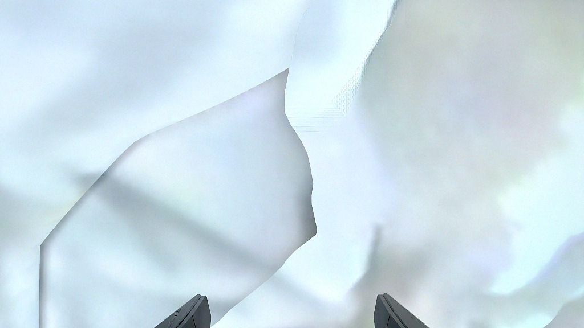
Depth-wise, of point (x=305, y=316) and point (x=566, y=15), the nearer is point (x=566, y=15).
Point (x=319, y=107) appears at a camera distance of 165 mm.
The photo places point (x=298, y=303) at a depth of 223 mm.
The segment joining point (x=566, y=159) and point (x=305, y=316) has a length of 120 mm.
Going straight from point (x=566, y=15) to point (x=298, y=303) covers 148 mm.
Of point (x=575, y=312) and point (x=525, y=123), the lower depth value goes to point (x=525, y=123).
